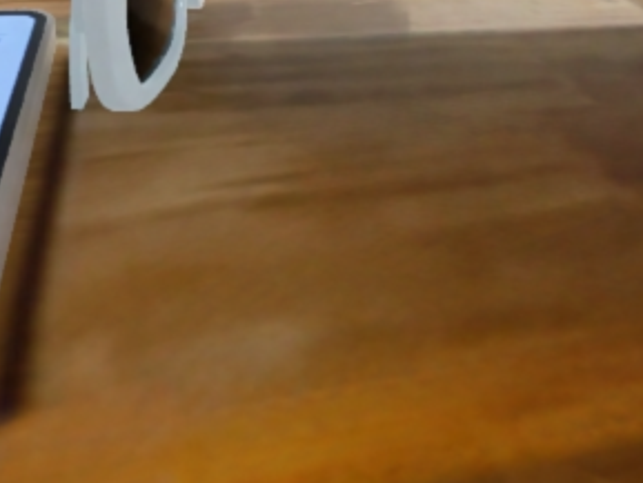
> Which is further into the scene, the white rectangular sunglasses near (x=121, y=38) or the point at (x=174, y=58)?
the point at (x=174, y=58)
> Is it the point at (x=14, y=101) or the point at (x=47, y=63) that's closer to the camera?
the point at (x=14, y=101)
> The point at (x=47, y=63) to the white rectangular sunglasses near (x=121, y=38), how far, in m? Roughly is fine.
0.05 m
